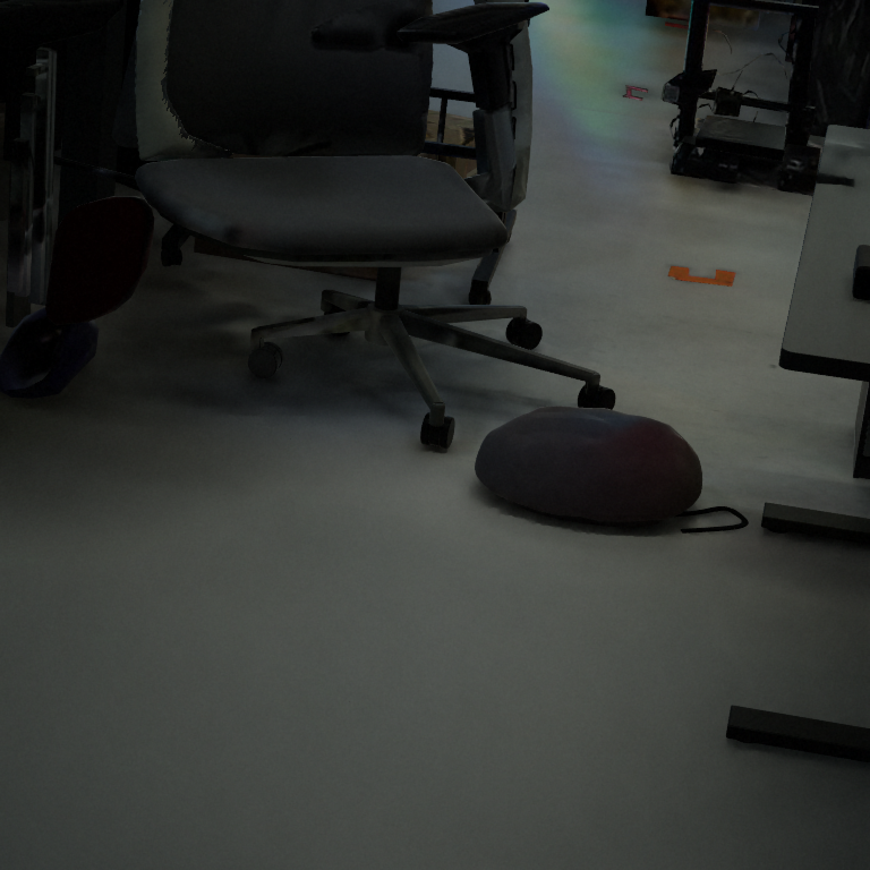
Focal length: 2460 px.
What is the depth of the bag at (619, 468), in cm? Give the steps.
True size ≈ 40.5 cm
Endpoints: (477, 455), (702, 476)
Apparent size = √((702 - 477)² + (476 - 455)²) = 226 px
Depth = focal length × true size / apparent size = 2460 × 40.5 / 226 = 440.8 cm
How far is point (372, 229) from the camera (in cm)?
454.7
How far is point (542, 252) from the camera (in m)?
5.813
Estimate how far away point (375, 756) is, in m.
3.548
